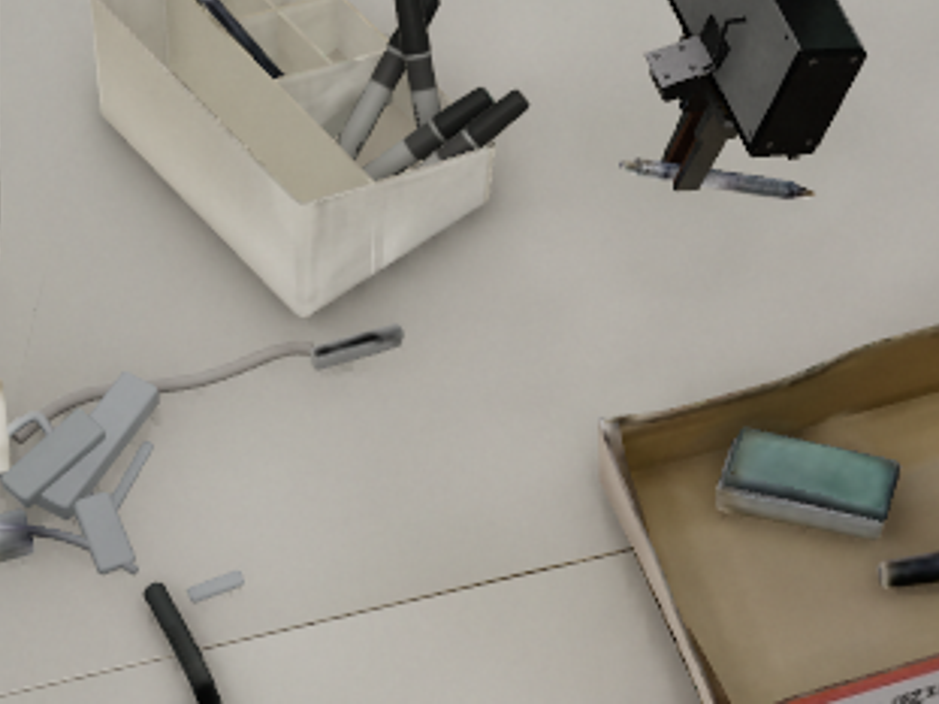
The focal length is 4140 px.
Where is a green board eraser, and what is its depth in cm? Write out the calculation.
Position in the image: (750, 469)
Endpoints: (725, 467), (890, 503)
Size in pixels = sqrt((890 - 725)^2 + (503 - 467)^2) = 169 px
Real size ≈ 10.3 cm
Depth = focal length * real size / size in pixels = 4140 * 10.3 / 169 = 252.3 cm
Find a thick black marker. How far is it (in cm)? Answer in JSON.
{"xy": [412, 28], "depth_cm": 267.5}
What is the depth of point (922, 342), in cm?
257.8
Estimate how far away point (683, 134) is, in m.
2.44
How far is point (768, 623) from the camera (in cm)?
250.4
